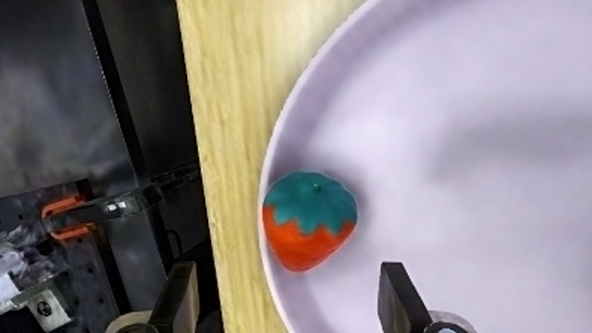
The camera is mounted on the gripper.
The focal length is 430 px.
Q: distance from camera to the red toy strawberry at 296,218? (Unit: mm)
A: About 185 mm.
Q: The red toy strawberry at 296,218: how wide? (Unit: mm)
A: About 46 mm.
